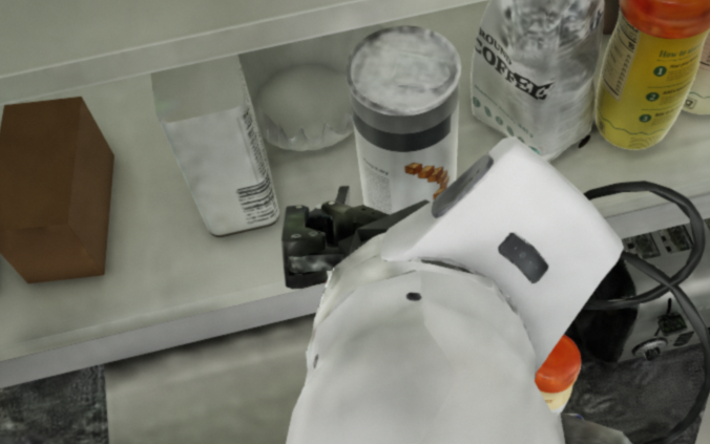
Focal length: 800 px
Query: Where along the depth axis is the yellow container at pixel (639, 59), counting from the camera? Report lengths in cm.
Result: 62.5
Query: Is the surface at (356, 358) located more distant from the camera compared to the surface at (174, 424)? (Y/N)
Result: N
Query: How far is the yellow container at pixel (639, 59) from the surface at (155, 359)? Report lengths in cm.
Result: 48.3
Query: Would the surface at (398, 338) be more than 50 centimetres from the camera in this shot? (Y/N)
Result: N
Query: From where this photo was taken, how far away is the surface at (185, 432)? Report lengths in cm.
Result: 68.4
